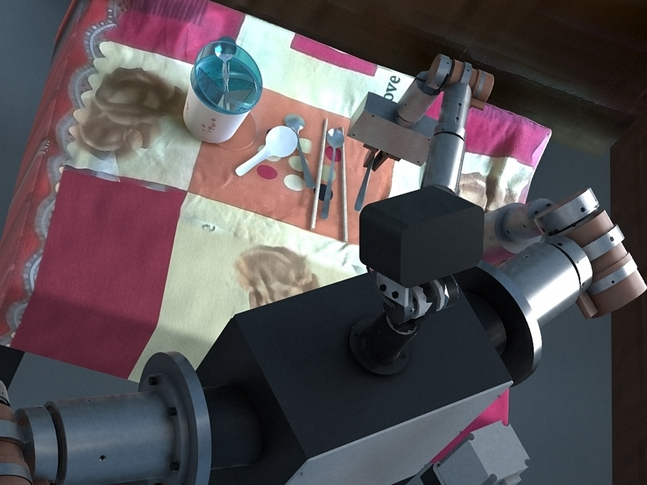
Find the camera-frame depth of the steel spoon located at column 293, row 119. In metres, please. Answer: 2.78 meters
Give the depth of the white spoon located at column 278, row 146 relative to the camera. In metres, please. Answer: 2.75 meters
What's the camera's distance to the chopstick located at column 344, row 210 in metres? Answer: 2.72 meters
